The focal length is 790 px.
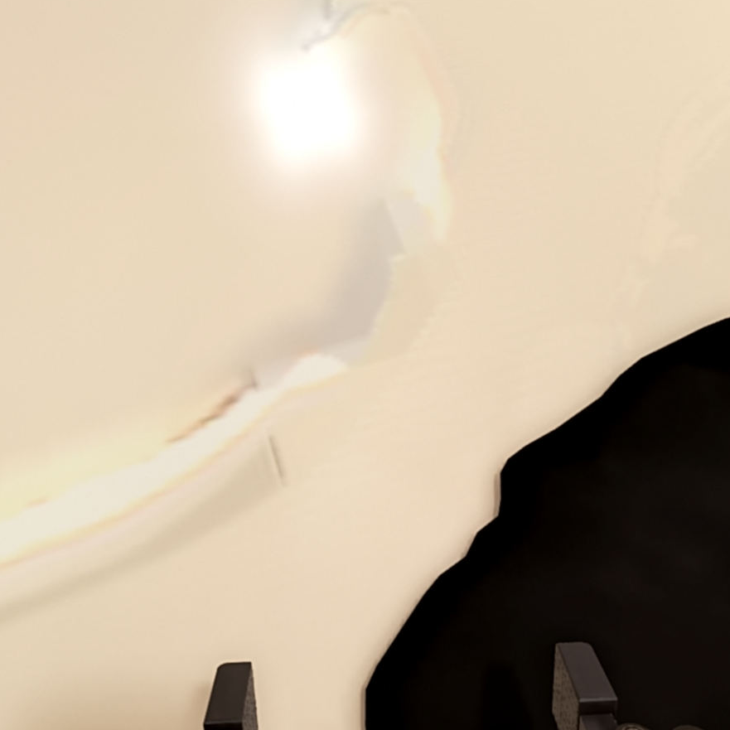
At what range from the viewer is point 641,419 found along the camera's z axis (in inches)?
9.08

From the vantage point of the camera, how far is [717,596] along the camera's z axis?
212mm

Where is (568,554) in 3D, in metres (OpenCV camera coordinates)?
(0.055, 0.051, 0.215)

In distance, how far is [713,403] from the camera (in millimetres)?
233

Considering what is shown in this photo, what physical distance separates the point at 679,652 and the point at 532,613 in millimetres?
39

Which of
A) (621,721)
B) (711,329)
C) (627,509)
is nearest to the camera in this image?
(621,721)

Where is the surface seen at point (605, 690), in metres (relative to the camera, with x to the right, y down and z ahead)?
(0.047, 0.064, 0.156)

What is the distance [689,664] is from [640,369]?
8.3 cm

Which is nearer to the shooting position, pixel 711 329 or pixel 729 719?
pixel 729 719

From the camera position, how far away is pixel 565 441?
0.751ft

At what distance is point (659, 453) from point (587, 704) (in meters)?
0.093

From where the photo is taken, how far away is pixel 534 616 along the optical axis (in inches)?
8.22

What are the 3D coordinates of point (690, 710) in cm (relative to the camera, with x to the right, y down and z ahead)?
(8.2, 8.7, 20.1)

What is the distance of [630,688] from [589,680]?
0.173 ft

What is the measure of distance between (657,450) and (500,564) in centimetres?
5.7

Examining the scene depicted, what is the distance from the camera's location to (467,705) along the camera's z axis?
0.656 ft

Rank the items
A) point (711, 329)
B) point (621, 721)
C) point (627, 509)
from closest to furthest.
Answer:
point (621, 721) < point (627, 509) < point (711, 329)

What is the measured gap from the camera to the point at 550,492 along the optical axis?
0.222 m

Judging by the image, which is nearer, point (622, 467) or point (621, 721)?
point (621, 721)

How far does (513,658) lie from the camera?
0.205 m

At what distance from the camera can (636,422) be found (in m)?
0.230

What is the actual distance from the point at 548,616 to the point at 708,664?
42 millimetres

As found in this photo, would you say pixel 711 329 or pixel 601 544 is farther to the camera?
pixel 711 329
